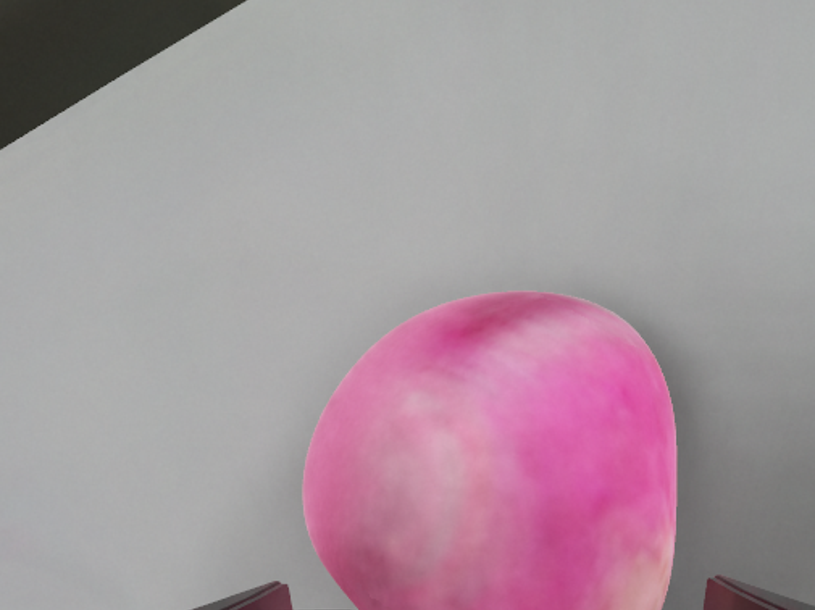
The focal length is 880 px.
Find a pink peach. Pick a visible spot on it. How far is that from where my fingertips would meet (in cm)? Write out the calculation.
Where the fingertips would meet: at (497, 599), depth: about 15.6 cm
Pink peach: at (538, 449), depth: about 14.0 cm
Ahead = object depth - fingertip depth = 14.0 - 15.6 = -1.6 cm
Right of the fingertips: about 0.6 cm
Down from the fingertips: about -3.0 cm
Total distance = sqrt(ahead^2 + right^2 + down^2) = sqrt((-1.6)^2 + 0.6^2 + (-3.0)^2) = 3.5 cm
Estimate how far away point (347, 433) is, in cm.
15.4
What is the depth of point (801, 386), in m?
0.213
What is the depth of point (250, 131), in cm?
23.1
